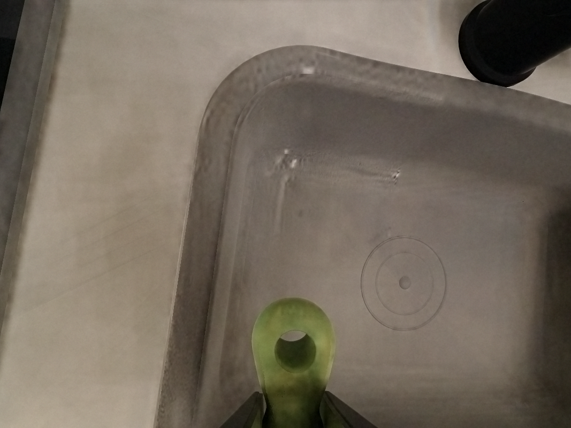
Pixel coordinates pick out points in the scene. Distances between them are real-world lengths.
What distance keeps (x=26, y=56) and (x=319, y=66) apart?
9.5cm

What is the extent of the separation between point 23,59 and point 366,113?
0.123 meters

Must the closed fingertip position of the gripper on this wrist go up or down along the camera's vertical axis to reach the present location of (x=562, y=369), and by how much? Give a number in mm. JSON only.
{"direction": "down", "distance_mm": 39}

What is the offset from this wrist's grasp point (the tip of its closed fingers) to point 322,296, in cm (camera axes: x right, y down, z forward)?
(2.1, -0.8, 8.6)

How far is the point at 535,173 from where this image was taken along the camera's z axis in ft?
0.545

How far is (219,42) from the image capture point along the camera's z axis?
0.106 metres

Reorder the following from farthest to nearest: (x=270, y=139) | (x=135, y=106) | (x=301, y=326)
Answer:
(x=270, y=139) > (x=135, y=106) > (x=301, y=326)

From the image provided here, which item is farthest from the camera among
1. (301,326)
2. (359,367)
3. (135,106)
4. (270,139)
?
(359,367)

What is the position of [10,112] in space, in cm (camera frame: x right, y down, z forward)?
(-8.5, -3.2, 8.8)

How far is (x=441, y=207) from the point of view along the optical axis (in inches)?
7.47

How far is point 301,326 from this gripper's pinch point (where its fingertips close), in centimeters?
3.1

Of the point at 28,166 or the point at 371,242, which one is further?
the point at 371,242

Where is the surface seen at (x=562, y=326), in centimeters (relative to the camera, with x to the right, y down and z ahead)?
(17.3, 7.0, 18.3)

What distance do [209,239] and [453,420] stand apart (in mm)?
178

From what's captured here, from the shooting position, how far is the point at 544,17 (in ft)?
0.311

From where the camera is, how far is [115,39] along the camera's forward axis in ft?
0.325

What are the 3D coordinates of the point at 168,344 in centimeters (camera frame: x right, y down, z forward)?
(-3.8, 4.2, 9.2)

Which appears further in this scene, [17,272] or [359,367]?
[359,367]

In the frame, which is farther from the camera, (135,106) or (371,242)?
(371,242)

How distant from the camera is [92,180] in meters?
0.095

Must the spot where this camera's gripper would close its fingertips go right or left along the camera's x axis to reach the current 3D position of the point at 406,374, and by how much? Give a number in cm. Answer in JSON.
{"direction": "right", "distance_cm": 7.3}

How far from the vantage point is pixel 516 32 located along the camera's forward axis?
10.4 cm

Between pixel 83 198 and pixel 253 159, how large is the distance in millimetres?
83

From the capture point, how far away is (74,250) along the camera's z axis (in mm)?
93

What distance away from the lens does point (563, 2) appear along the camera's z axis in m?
0.088

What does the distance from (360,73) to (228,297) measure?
0.115 m

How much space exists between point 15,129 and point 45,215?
2.8cm
